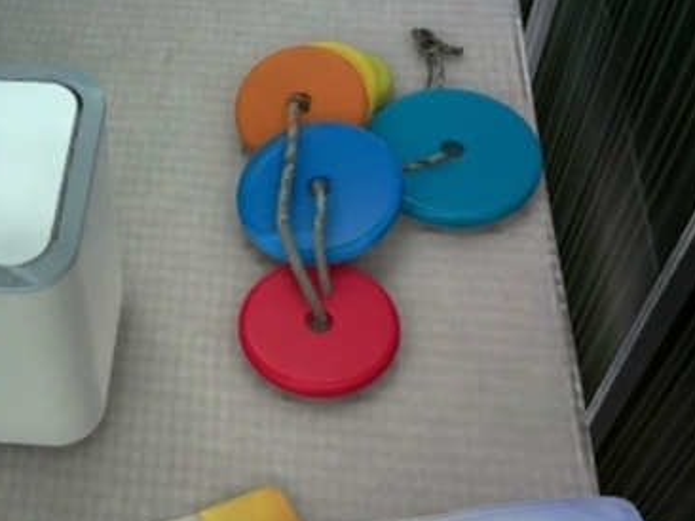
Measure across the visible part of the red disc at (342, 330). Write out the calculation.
Real size ≈ 9.5 cm
Edge pixels: (239, 334), (400, 328)
Size in the image = sqrt((400 - 239)^2 + (334 - 328)^2) = 161 px
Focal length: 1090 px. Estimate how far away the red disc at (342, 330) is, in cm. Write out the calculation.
Distance from the camera = focal length * real size / size in the image = 1090 * 9.5 / 161 = 64.3 cm
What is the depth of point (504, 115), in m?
0.730
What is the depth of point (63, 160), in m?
0.517
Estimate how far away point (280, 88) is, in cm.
72.6
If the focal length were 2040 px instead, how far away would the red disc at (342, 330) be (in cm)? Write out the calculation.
Distance from the camera = focal length * real size / size in the image = 2040 * 9.5 / 161 = 120.4 cm
